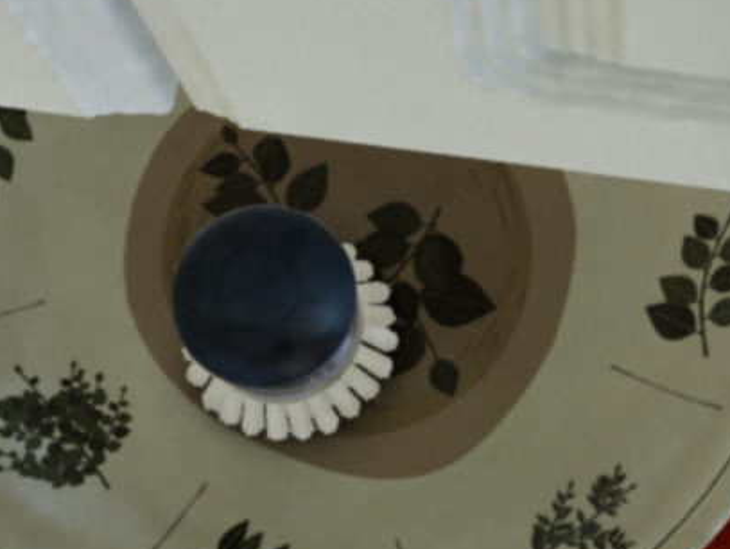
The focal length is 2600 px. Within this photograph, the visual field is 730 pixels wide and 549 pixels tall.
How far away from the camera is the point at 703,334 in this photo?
0.852 meters

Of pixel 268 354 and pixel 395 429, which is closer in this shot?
pixel 268 354

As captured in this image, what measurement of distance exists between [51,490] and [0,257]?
84 millimetres

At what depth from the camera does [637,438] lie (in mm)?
850

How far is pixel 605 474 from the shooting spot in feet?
2.786

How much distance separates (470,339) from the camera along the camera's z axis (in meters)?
0.875

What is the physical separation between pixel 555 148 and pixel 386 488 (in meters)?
0.391

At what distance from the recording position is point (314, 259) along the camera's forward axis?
2.646 ft

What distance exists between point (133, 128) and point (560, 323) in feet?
0.535

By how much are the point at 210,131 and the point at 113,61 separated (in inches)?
16.17

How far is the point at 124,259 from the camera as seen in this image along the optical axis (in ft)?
2.927

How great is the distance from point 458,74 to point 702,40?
0.181 feet

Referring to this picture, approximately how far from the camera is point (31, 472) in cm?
86.2

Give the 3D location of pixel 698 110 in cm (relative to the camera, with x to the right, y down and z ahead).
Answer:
(5.8, -2.9, 45.2)

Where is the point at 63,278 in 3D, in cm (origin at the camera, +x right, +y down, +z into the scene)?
(-10.3, 0.2, 89.0)

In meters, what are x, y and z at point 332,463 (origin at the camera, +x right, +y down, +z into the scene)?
(-0.011, 0.063, 0.869)

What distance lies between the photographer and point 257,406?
860mm

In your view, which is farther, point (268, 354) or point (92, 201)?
point (92, 201)

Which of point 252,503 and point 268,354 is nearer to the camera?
point 268,354

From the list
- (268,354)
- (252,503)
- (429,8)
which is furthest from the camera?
(252,503)

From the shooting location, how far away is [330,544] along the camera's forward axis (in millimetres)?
859

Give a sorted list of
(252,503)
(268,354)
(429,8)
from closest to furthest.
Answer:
(429,8)
(268,354)
(252,503)

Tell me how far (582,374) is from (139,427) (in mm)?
150
